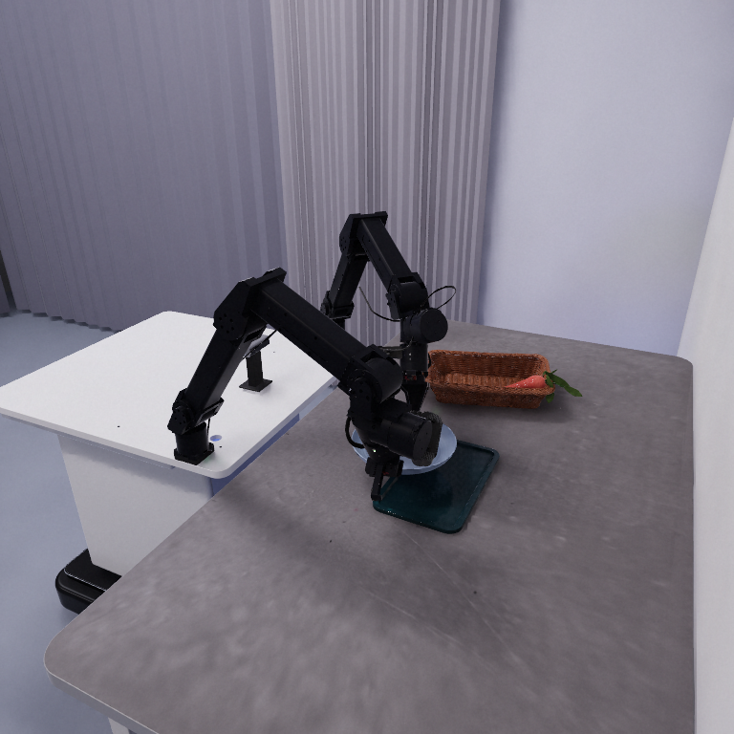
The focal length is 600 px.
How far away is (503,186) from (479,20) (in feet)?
1.878

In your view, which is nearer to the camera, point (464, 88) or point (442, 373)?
point (442, 373)

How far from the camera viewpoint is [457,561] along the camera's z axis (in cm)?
93.0

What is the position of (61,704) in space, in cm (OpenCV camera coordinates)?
(-77.8, 86.1, 152.6)

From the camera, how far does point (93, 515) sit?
5.363 ft

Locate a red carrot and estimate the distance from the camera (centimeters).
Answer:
(530, 383), 131.5 centimeters

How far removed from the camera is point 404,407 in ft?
2.871

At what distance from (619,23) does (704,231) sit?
2.442 feet

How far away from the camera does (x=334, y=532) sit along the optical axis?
3.251 ft

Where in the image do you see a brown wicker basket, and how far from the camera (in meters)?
(471,373), 1.482 meters

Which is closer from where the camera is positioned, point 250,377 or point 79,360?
point 250,377

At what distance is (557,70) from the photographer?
6.788 feet

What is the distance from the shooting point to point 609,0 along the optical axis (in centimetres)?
192.8

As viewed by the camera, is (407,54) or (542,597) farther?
(407,54)

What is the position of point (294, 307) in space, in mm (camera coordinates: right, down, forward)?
(-107, -89, 891)

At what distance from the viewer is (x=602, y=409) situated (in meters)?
1.349

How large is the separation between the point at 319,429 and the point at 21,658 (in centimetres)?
114.3

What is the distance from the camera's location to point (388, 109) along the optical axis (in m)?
2.351

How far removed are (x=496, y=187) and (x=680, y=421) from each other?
1315mm
